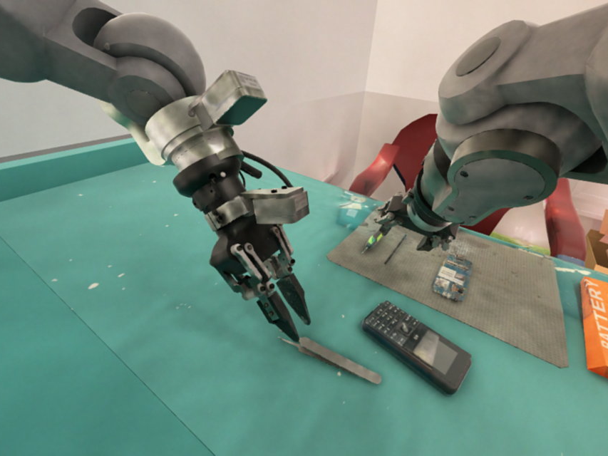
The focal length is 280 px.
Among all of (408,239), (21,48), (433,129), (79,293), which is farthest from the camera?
(433,129)

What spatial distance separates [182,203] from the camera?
0.63 metres

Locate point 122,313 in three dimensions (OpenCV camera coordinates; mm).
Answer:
(-236, 112, 385)

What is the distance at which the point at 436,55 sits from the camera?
1.51 m

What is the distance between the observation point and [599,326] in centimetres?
35.4

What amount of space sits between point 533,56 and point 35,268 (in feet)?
2.04

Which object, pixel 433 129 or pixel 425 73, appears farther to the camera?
pixel 425 73

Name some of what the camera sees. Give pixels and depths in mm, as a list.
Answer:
- orange packet (606, 356): 318 mm
- black keypad phone (389, 320): 360 mm
- silver tweezers (306, 345): 331 mm
- blue circuit board (457, 271): 463 mm

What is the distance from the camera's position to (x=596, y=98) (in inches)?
3.84

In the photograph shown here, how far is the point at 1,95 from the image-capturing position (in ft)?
1.95

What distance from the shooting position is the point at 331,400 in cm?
29.4

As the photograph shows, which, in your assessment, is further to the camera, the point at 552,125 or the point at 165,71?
the point at 165,71

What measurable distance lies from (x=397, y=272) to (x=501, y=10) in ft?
5.24

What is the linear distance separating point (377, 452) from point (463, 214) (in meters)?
0.23

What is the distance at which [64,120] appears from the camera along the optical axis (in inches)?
26.96

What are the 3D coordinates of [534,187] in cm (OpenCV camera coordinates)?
(12.9, -2.3, 14.9)

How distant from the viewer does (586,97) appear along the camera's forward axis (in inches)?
4.32

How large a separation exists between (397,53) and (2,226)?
1.86 metres
